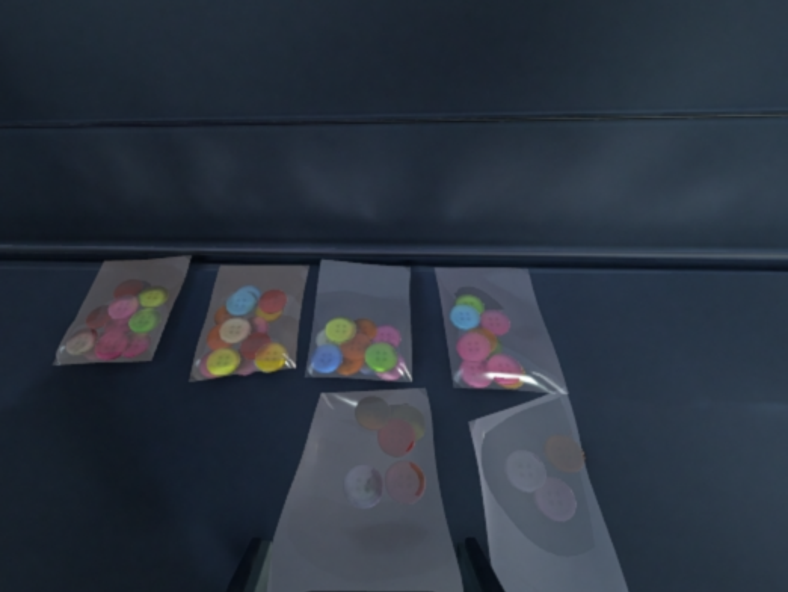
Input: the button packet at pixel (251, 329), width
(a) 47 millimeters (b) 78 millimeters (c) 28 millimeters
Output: a
